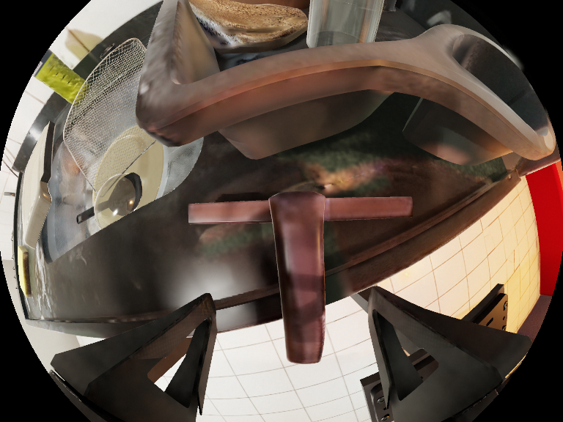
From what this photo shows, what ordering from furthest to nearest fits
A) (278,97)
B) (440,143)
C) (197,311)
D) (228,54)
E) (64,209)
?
(64,209) > (228,54) > (440,143) > (197,311) > (278,97)

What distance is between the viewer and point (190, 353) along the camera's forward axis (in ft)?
0.222

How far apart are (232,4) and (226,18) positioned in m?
0.023

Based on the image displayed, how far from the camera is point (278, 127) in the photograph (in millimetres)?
86

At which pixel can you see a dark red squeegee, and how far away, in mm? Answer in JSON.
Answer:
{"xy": [306, 258], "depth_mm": 102}

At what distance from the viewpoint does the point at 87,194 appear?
30.2 cm

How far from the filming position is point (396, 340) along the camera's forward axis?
0.218ft

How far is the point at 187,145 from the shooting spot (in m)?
0.294

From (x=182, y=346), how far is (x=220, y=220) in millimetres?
510

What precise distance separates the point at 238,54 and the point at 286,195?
0.475 feet

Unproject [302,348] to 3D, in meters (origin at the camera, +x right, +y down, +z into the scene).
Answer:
(0.014, 0.090, 0.107)

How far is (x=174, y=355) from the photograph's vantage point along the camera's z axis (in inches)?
13.54

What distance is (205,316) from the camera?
0.077 meters

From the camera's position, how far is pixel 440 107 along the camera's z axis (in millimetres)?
68

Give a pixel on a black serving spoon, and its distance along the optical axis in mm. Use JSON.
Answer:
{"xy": [131, 177], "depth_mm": 238}

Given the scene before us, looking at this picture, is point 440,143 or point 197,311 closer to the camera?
point 197,311

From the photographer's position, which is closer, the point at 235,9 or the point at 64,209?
the point at 235,9

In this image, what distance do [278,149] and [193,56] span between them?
73 mm

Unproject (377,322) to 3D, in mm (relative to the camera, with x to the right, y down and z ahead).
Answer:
(47, 54, 77)
